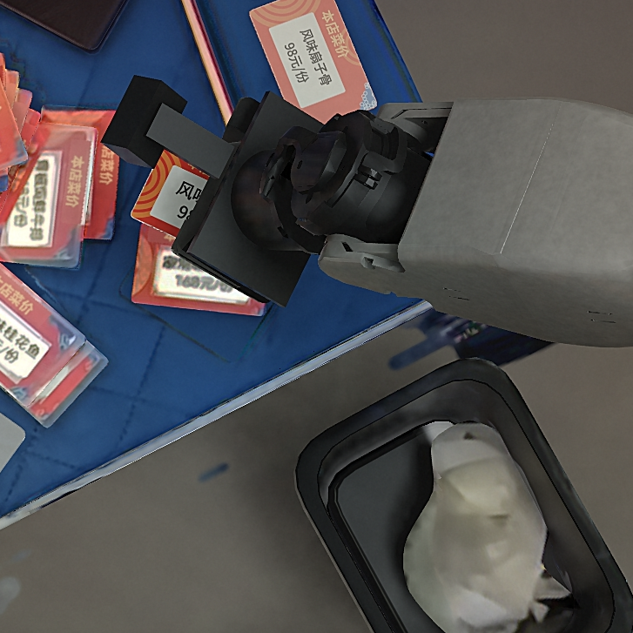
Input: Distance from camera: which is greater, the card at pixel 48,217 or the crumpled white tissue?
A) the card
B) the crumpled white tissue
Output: B
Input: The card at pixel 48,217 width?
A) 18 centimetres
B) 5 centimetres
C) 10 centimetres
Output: B
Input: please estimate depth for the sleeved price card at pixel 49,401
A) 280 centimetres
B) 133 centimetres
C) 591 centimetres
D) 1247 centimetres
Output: B
